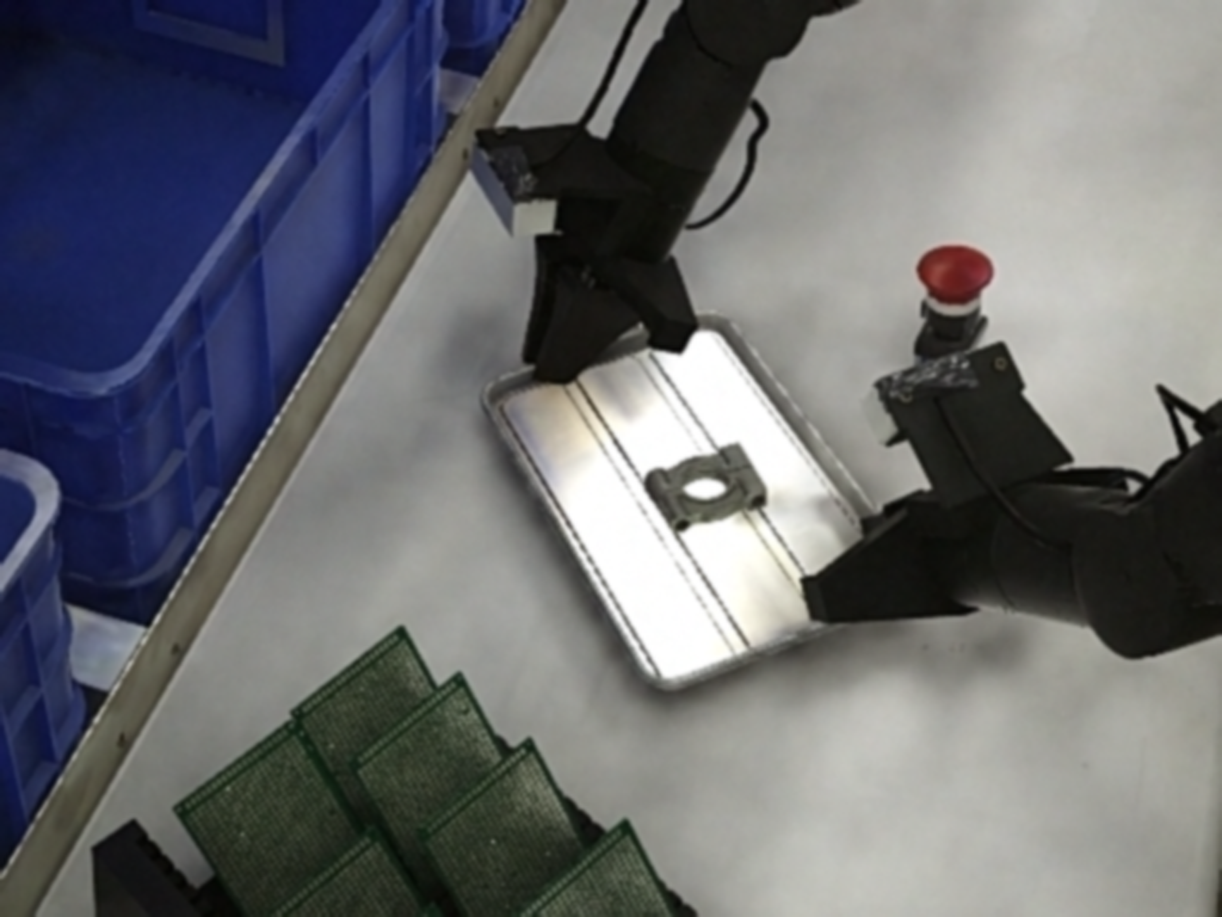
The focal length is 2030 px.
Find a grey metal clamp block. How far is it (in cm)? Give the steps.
Position in the image: (731, 474)
Edge pixels: (656, 504), (756, 472)
Apparent span = sqrt((756 - 656)^2 + (504 - 472)^2) = 105 px
Actual span: about 5.2 cm
Depth = focal length * actual span / apparent span = 2030 * 5.2 / 105 = 100.5 cm
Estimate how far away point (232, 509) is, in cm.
101.3
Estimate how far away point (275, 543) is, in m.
1.038
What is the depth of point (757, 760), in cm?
91.9
